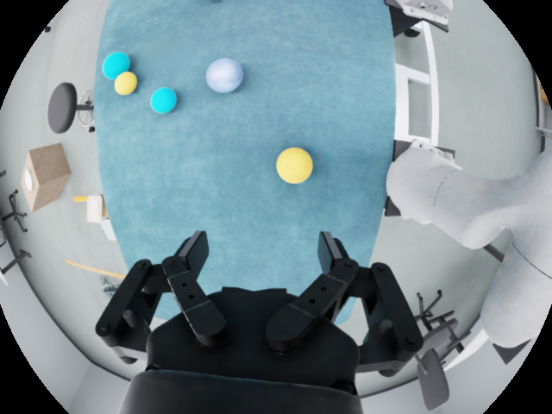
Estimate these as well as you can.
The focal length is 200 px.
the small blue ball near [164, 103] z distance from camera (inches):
11.0
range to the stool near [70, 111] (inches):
21.4
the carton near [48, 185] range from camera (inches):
32.3
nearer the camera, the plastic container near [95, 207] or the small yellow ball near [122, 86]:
small yellow ball
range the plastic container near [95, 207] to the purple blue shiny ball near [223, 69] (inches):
44.8
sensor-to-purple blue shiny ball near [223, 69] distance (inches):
9.9
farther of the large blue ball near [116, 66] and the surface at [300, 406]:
large blue ball near [116, 66]
